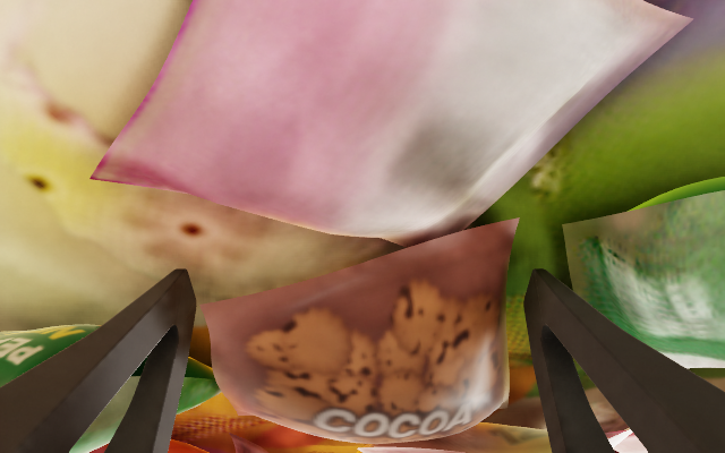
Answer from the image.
Depth reading at the brown biscuit packet at (x=409, y=317) (cm)?

11.9 cm

Any idea how far the brown biscuit packet at (x=409, y=317) is from pixel (x=366, y=387) (cm)?

1.9 cm

Depth to pixel (x=307, y=208), please. (in cm)

10.0 cm

Is the separation between pixel (x=205, y=0) and the camera under 4 cm? Reply YES or NO.

NO

Estimate, in the real 3D scene, the distance from pixel (x=685, y=234) to pixel (x=482, y=136). (in cm)

4.9 cm

Which object has the greater depth, pixel (x=366, y=387) or pixel (x=523, y=97)?

pixel (x=366, y=387)

